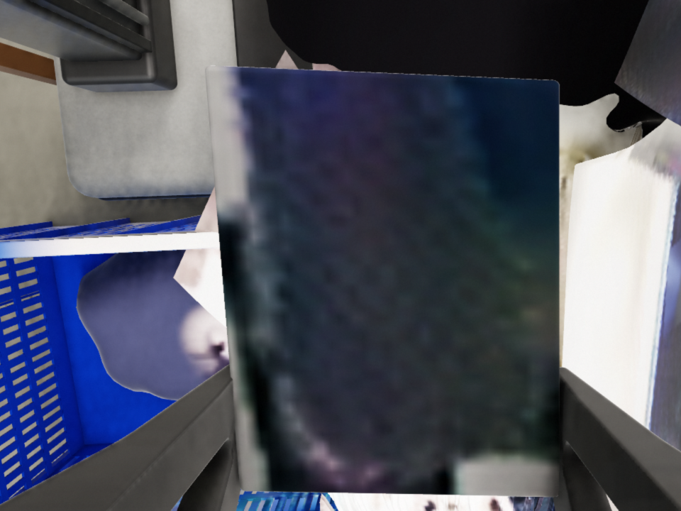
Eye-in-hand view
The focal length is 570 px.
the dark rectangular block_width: 6 cm.
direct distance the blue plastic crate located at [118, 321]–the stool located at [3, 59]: 40 cm.
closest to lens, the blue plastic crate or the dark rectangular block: The dark rectangular block.
